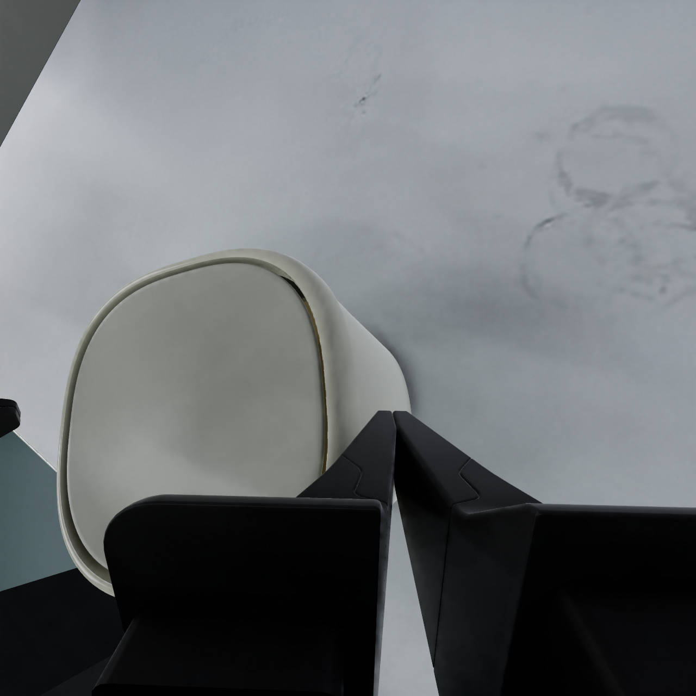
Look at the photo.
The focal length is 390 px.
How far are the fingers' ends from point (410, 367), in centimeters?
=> About 14.4cm.
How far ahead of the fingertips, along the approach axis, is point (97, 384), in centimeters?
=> About 4.4cm.
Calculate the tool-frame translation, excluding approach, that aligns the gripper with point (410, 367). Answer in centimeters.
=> Right: 2.5cm, down: 3.4cm.
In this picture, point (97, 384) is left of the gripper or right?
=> Left.
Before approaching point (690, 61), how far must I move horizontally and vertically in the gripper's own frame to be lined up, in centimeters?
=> Right: 19.1cm, up: 15.0cm.
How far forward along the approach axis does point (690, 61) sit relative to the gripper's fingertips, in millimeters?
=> About 184mm.
